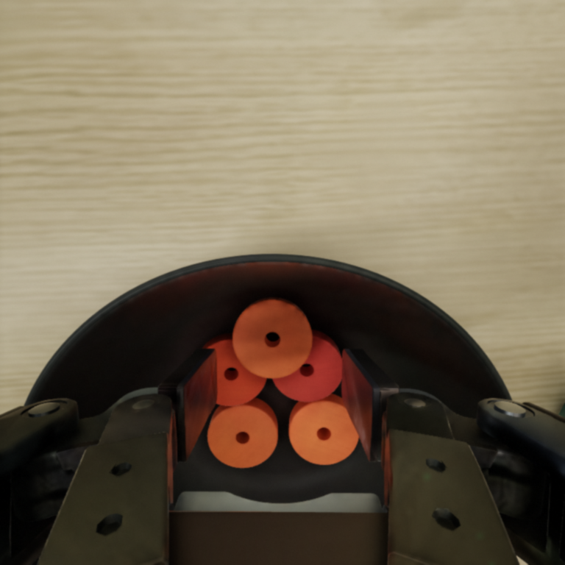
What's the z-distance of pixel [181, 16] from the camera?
13.0 cm.
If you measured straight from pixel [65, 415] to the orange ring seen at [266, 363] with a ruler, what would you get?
8.1 cm.
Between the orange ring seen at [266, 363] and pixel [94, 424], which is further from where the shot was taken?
The orange ring seen at [266, 363].
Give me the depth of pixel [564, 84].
13.8 cm.
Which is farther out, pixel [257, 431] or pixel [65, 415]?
Pixel [257, 431].
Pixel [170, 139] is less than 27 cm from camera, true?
Yes.
